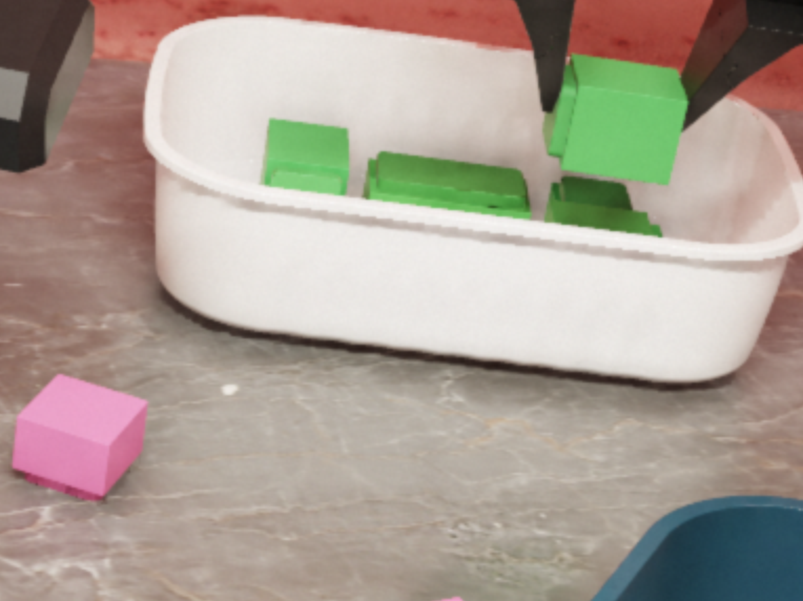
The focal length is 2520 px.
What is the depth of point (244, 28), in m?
0.990
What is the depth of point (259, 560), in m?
0.783
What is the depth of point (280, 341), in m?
0.907
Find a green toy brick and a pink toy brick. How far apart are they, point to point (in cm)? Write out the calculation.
Green toy brick: at (623, 133), depth ≈ 86.5 cm
Pink toy brick: at (104, 429), depth ≈ 79.0 cm
Difference across the image ≈ 19.7 cm
Depth difference = 86.5 − 79.0 = 7.5 cm
Distance = √(difference across the image² + depth difference²) = √(19.7² + 7.5²) = 21.1 cm
